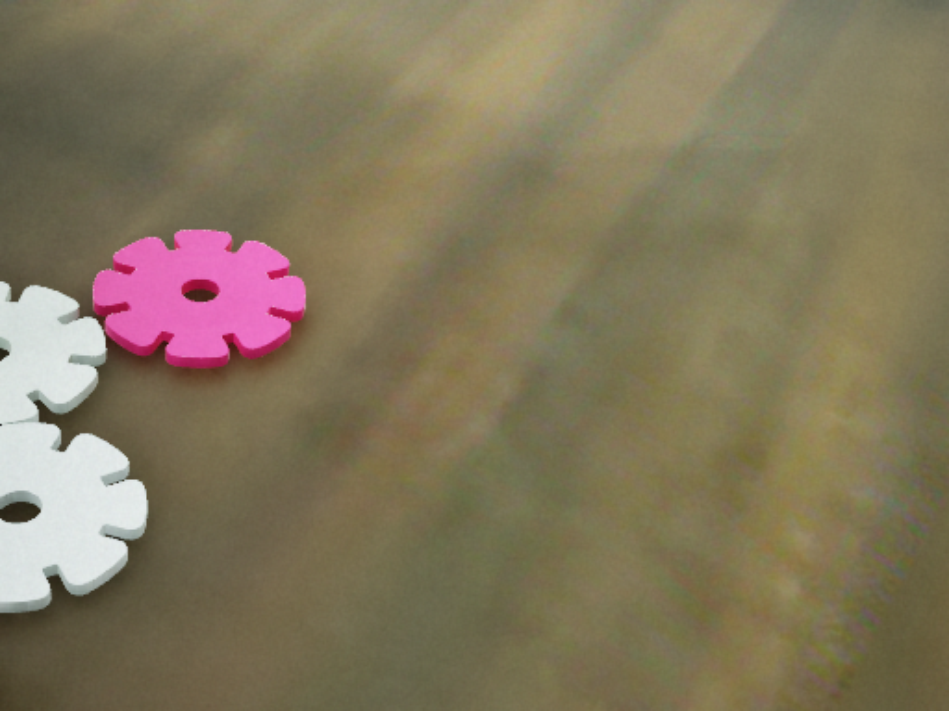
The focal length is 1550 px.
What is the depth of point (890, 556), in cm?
21.5
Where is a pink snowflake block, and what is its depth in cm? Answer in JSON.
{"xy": [132, 295], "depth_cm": 23.5}
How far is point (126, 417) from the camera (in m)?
0.218
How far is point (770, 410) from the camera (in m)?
0.237
